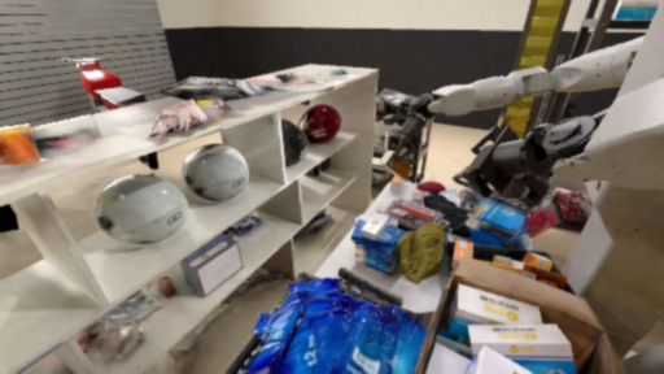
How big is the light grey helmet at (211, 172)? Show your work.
Physical span ≈ 27.5 cm
Edges: (181, 172), (248, 172)
Apparent span = 248 − 181 = 67 px
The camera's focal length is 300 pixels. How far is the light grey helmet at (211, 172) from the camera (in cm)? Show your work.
Distance = focal length × physical span / apparent span = 300 × 27.5 / 67 = 123.1 cm
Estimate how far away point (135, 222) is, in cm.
98.5
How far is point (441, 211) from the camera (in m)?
1.10
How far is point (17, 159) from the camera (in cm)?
64.5
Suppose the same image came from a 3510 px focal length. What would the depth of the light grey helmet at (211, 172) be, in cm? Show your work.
Distance = focal length × physical span / apparent span = 3510 × 27.5 / 67 = 1440.7 cm
